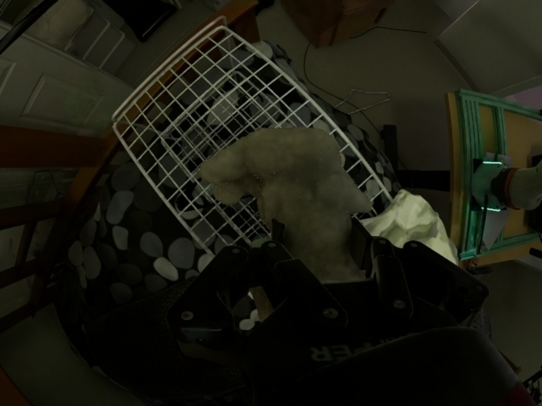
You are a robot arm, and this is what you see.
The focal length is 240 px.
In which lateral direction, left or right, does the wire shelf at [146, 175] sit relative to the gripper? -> Left
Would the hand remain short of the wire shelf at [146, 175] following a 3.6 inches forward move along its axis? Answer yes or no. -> Yes
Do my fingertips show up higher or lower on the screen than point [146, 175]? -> Lower
